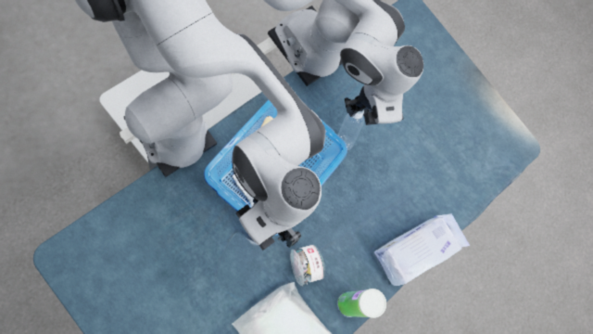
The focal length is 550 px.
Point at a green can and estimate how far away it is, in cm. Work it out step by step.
Position in the image: (345, 305)
Opposite edges: (351, 291), (352, 316)
Size in the image = sqrt((352 - 351)^2 + (316 - 291)^2) = 25 px
Real size: about 6.3 cm
Depth = focal length * real size / size in the image = 550 * 6.3 / 25 = 138.6 cm
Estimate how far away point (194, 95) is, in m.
1.185
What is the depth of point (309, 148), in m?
0.994
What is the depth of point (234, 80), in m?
2.239
